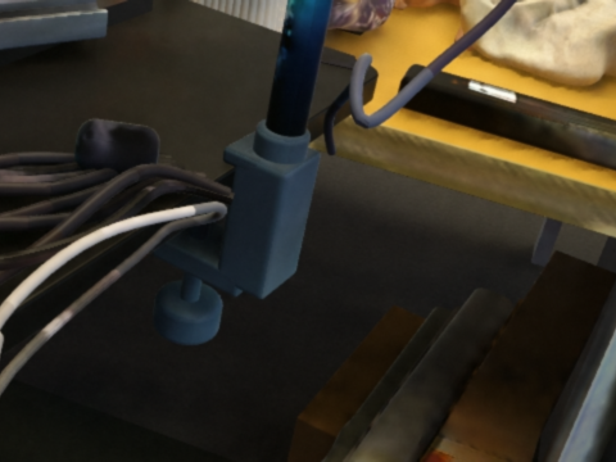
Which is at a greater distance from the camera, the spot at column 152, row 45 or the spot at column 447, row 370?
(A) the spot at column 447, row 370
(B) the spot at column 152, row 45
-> A
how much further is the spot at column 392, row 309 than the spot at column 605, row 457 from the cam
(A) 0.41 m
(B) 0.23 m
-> A
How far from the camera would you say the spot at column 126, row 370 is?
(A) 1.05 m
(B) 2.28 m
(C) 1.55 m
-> C
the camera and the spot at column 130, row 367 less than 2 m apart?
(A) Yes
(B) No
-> A
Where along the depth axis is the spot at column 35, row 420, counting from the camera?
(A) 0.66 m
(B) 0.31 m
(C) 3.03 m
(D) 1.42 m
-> D
